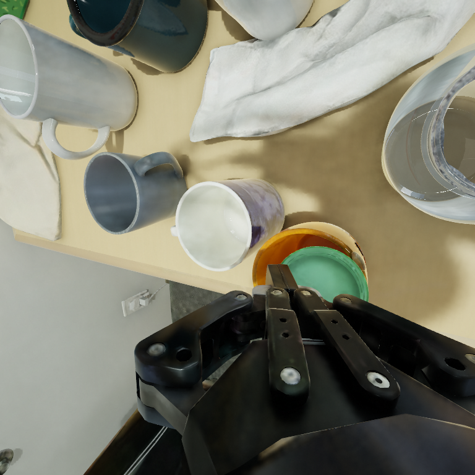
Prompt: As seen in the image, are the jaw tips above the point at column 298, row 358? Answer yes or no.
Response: Yes.

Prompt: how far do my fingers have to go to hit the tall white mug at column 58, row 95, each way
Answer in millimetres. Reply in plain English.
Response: 205 millimetres left, 140 millimetres up and 131 millimetres forward from the fingertips.

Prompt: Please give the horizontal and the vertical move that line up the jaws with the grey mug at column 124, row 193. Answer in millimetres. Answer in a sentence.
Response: 174 millimetres left and 36 millimetres up should do it.

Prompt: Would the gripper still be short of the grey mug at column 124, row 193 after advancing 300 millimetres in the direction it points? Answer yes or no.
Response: no

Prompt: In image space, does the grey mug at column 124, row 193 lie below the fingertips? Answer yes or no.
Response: No.

